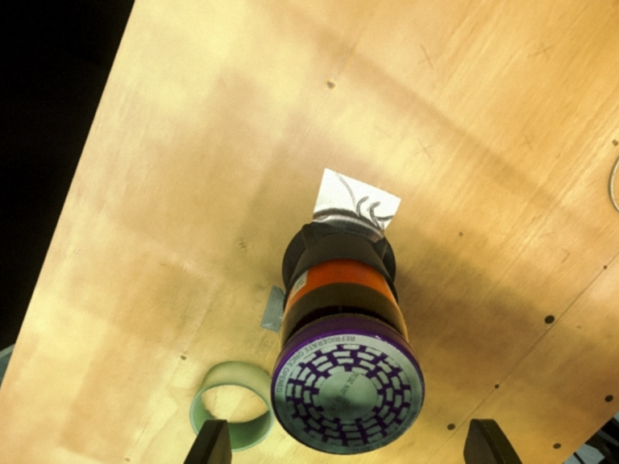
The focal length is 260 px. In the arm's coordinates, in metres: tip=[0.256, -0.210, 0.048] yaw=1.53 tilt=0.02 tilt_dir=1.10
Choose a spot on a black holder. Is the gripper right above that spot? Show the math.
Black holder: at (345, 224)
Spot straight below the gripper: (347, 393)
Error right in the image ≈ 0.007 m
Error up in the image ≈ 0.046 m
Image right, in the arm's axes = (cos(yaw), sin(yaw)) = (cos(1.53), sin(1.53)) = (0.041, 0.999)
Image up, in the arm's axes = (-sin(yaw), cos(yaw)) = (-0.999, 0.041)
Move = error right · image right + error up · image up = 0.007 · (0.041, 0.999) + 0.046 · (-0.999, 0.041) = (-0.046, 0.009) m
Target = tip + move = (0.256, -0.210) + (-0.046, 0.009) = (0.210, -0.201) m
Length of the move = √((-0.046)² + 0.009²) = 0.047 m
Lined up (within 0.02 m)? 0.047 ≥ 0.02, so no
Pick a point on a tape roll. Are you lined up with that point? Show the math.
Tape roll: at (262, 428)
Spot straight below the gripper: (347, 393)
Error right in the image ≈ -0.077 m
Error up in the image ≈ -0.168 m
Image right, in the arm's axes = (cos(yaw), sin(yaw)) = (cos(1.53), sin(1.53)) = (0.041, 0.999)
Image up, in the arm's axes = (-sin(yaw), cos(yaw)) = (-0.999, 0.041)
Move = error right · image right + error up · image up = -0.077 · (0.041, 0.999) + (-0.168) · (-0.999, 0.041) = (0.165, -0.084) m
Target = tip + move = (0.256, -0.210) + (0.165, -0.084) = (0.421, -0.294) m
Length of the move = √(0.165² + (-0.084)²) = 0.185 m
Lined up (within 0.02 m)? 0.185 ≥ 0.02, so no
